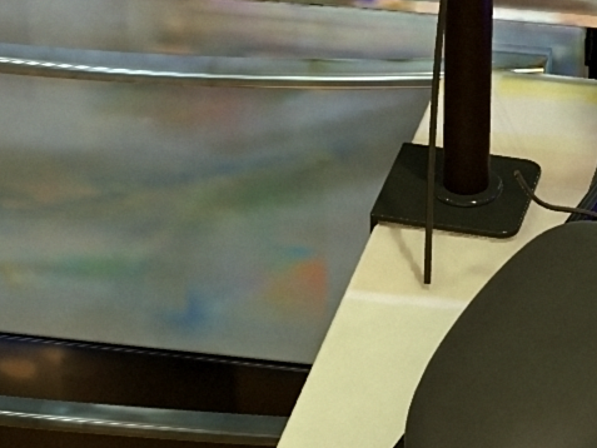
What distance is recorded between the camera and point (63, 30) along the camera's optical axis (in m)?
2.106

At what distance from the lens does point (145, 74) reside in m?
2.037

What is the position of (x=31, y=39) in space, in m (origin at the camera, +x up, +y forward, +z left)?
(0.121, 2.115, 0.174)

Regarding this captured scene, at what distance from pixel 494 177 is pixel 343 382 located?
20.0 centimetres

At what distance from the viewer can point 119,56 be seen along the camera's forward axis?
6.713 feet

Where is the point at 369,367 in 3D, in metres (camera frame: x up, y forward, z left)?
(-0.076, 1.721, -0.038)

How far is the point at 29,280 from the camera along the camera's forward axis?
7.306 feet

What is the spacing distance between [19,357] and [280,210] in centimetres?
24.0

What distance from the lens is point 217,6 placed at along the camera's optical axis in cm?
207.2

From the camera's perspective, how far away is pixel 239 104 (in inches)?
83.11

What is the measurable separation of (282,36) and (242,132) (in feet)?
0.265

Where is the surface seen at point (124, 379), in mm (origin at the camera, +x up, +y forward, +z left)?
(-109, 2260, 122)

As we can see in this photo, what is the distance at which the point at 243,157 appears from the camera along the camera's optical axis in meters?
2.134

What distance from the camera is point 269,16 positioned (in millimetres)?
2069

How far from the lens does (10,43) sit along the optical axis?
2120 mm
